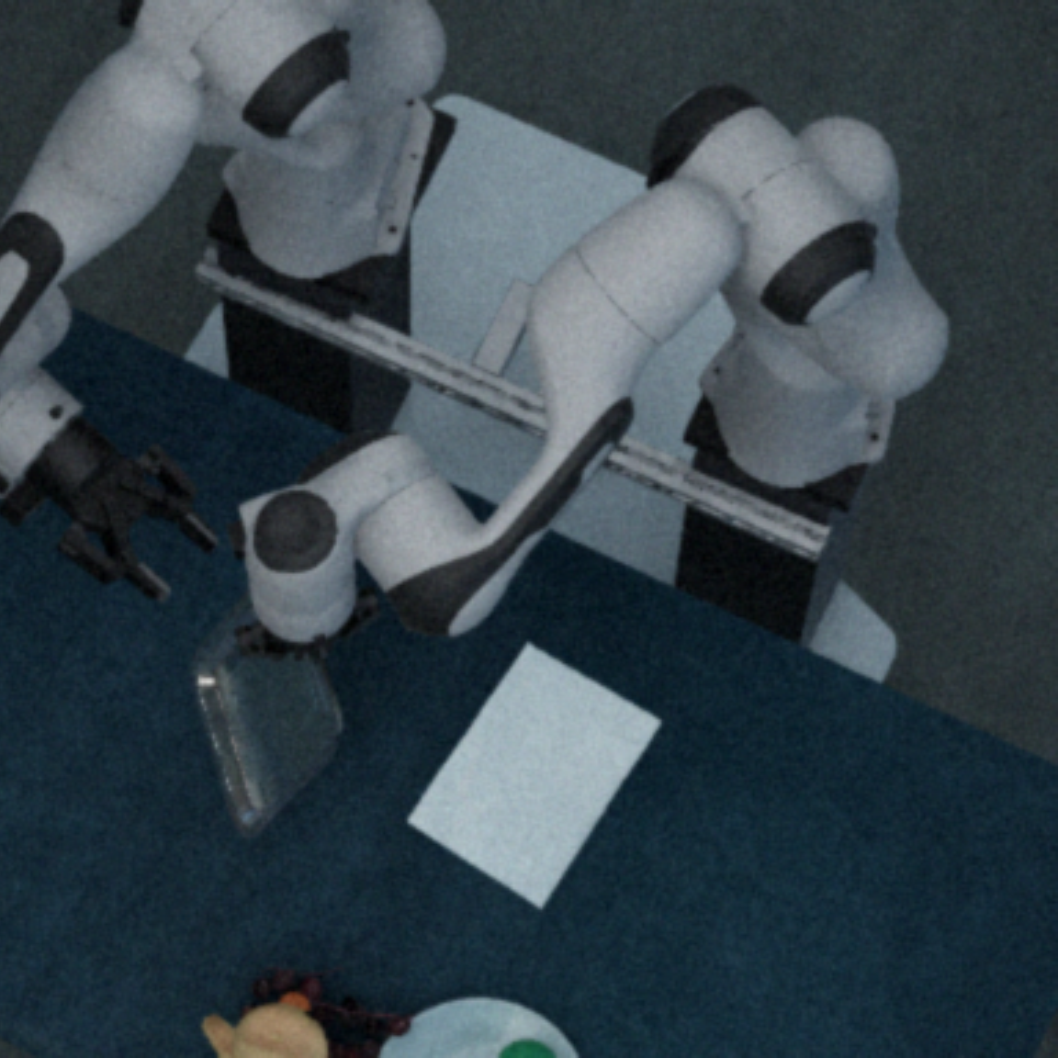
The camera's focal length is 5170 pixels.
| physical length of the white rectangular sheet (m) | 0.2 |
